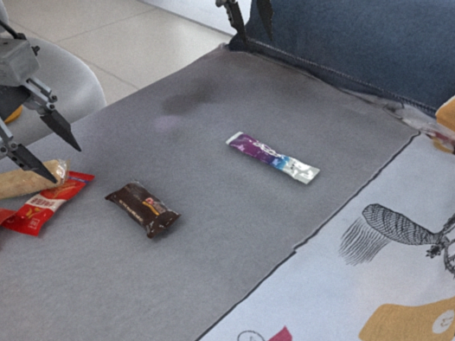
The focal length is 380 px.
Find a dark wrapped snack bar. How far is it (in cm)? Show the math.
Pixel: (133, 202)
Edges: (132, 218), (153, 194)
Size in pixels = √((153 - 132)² + (218 - 194)²) = 32 px
Real size ≈ 4.5 cm
Depth = focal length × real size / size in pixels = 380 × 4.5 / 32 = 53.4 cm
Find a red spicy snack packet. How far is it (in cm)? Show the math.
Pixel: (34, 220)
Edges: (16, 231), (85, 174)
Size in pixels = √((85 - 16)² + (231 - 174)²) = 89 px
Real size ≈ 12.6 cm
Depth = focal length × real size / size in pixels = 380 × 12.6 / 89 = 53.8 cm
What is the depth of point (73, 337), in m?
0.406
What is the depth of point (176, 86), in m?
0.766
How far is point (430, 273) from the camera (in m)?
0.427
